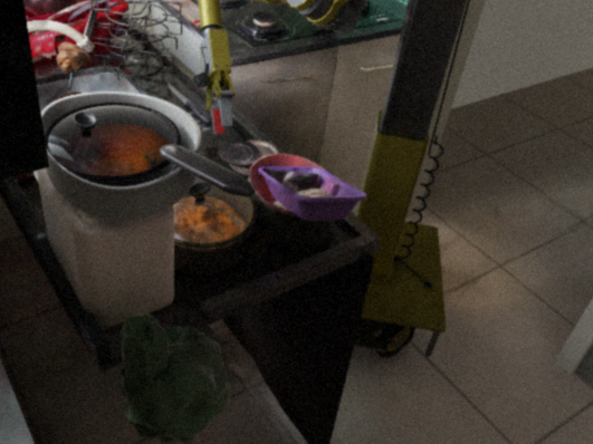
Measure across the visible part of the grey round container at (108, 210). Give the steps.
Physical span ≈ 18.2 cm
Opposite edges: (51, 182), (181, 198)
Apparent span = √((181 - 51)² + (198 - 182)²) = 131 px
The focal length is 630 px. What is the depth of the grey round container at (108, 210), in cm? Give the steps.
Distance = focal length × physical span / apparent span = 630 × 18.2 / 131 = 87.5 cm
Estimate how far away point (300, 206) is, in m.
1.034
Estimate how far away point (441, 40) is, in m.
1.535
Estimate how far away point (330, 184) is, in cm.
115.8
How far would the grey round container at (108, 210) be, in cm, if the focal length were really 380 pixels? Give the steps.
Distance = focal length × physical span / apparent span = 380 × 18.2 / 131 = 52.8 cm
